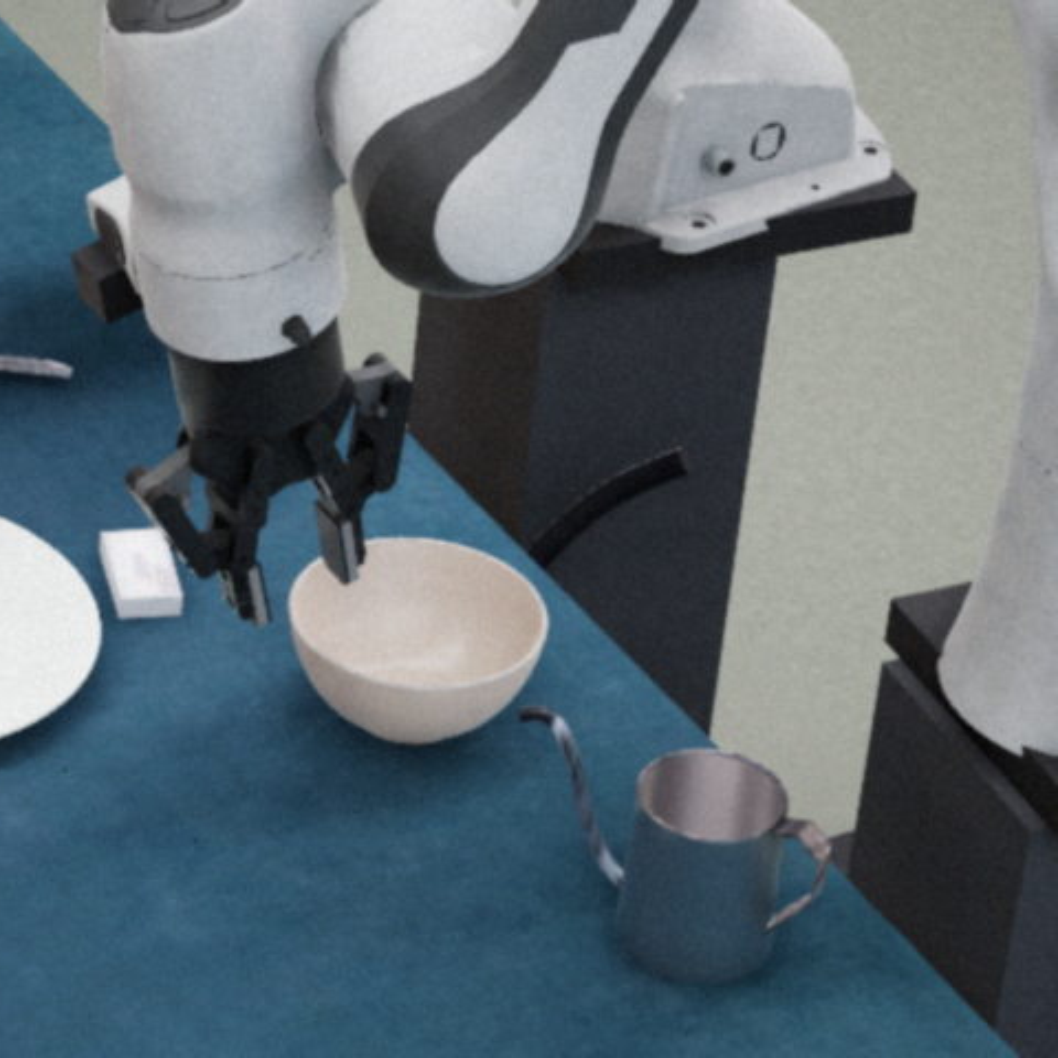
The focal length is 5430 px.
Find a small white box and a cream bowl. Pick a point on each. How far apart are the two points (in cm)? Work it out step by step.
Small white box: pixel (144, 565), depth ≈ 259.3 cm
Cream bowl: pixel (400, 673), depth ≈ 254.5 cm
Gap across the image ≈ 13.2 cm
Depth gap = 259.3 - 254.5 = 4.8 cm
Distance = sqrt(gap across the image^2 + depth gap^2) = sqrt(13.2^2 + 4.8^2) = 14.0 cm
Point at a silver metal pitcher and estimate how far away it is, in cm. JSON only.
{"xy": [724, 843], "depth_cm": 233.8}
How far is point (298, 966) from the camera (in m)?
2.37
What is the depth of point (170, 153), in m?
2.23
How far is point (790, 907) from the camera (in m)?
2.37
